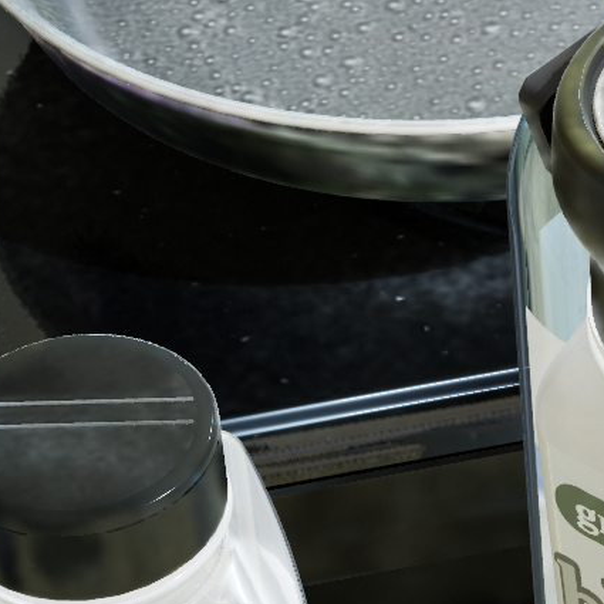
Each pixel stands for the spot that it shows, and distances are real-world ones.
d(pixel (405, 327), pixel (252, 164)):
53 mm
pixel (446, 199) depth (from camera):
999 mm
real distance pixel (215, 373) to pixel (334, 155):
58 mm
estimated depth of pixel (405, 327):
999 mm
pixel (80, 468)/pixel (215, 373) farther from lens:
pixel (215, 373)
depth reading for pixel (252, 164):
1003 mm
